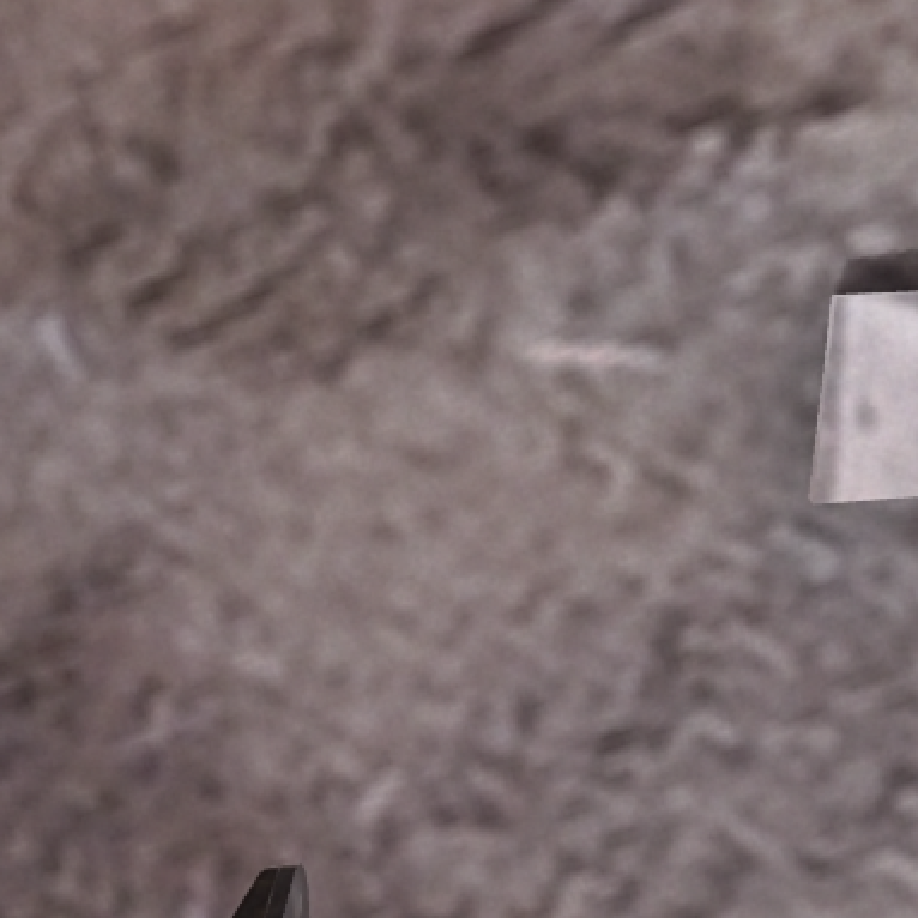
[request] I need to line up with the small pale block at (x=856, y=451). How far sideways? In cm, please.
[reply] About 2.6 centimetres right, I think.
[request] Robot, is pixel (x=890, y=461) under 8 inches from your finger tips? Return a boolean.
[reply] True
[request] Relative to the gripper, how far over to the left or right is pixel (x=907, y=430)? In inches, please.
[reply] It comes to 1.3 inches right.
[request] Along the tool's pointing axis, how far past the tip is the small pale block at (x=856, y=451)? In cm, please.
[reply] 9.3 centimetres ahead.
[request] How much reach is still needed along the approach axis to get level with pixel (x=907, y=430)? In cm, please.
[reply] I'd say 9.4 centimetres.
